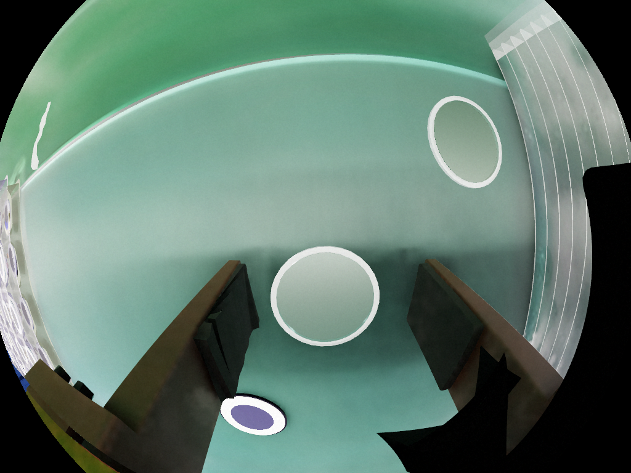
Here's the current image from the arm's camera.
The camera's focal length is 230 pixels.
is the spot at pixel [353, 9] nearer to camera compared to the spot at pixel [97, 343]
Yes
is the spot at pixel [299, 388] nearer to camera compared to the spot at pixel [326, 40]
No
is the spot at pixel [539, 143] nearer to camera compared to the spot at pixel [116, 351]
Yes
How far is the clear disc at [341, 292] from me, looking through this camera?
The depth at the clear disc at [341, 292] is 93 millimeters.
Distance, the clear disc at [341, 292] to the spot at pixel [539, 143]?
The clear disc at [341, 292] and the spot at pixel [539, 143] sit about 137 millimeters from each other.
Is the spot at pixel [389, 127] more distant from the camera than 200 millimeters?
No
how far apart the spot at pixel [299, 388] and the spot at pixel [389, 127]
The spot at pixel [299, 388] and the spot at pixel [389, 127] sit about 136 millimeters from each other.
